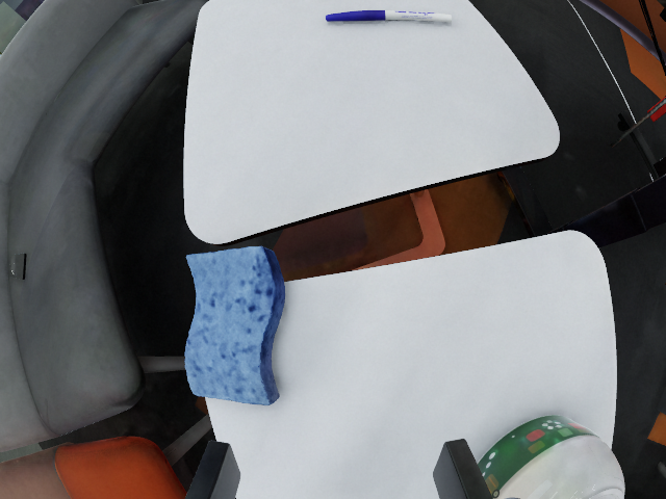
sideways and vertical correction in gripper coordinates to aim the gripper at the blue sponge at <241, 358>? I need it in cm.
It's 6.4 cm left and 2.4 cm down.
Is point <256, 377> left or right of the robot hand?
Going by the photo, left.
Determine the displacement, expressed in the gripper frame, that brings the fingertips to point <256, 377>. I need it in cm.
It's 5.3 cm left, 3.5 cm down and 8.6 cm forward in the gripper's frame.
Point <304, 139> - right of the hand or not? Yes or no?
no
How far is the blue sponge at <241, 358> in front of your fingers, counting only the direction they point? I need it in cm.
Looks like 9.3 cm.
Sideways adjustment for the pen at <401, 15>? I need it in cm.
About 7.1 cm right, I think.
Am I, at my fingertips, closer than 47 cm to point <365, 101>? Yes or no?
yes
